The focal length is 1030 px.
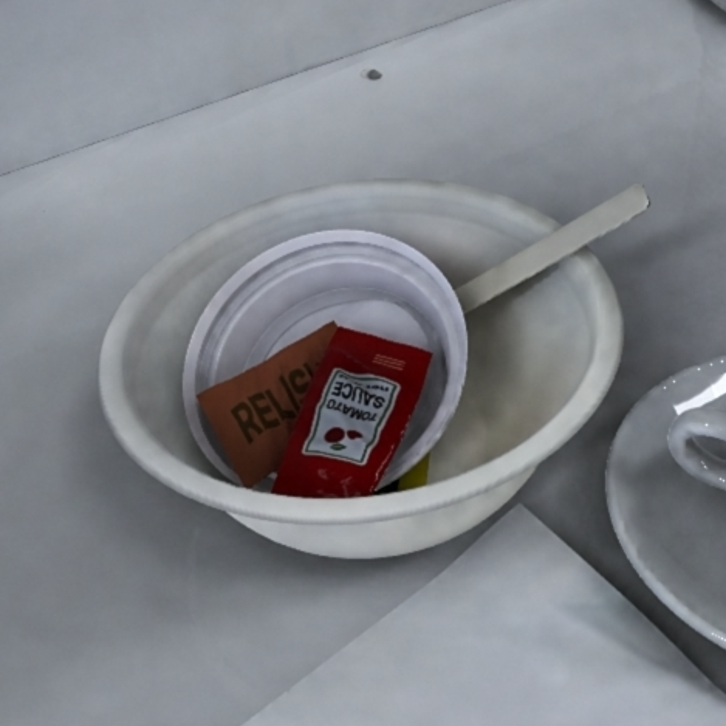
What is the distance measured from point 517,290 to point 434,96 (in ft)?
0.670

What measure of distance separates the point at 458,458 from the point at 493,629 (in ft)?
0.203

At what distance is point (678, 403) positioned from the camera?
0.319m

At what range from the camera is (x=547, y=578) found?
290 mm

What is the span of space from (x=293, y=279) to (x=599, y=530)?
0.128 m

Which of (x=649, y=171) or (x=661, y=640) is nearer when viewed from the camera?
(x=661, y=640)

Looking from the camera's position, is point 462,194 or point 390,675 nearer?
point 390,675

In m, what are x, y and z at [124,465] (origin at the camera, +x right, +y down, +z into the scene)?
(-0.079, 0.034, 0.348)

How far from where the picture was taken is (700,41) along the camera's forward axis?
1.751 ft

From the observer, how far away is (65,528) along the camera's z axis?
33.0cm

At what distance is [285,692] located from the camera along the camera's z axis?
0.277 meters

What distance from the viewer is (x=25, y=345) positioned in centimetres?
40.1

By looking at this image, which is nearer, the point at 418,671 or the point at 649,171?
the point at 418,671

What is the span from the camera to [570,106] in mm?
496

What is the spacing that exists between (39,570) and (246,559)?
0.209 ft

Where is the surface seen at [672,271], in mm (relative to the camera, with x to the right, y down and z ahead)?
(120, -35, 393)

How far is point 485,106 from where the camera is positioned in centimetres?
50.5
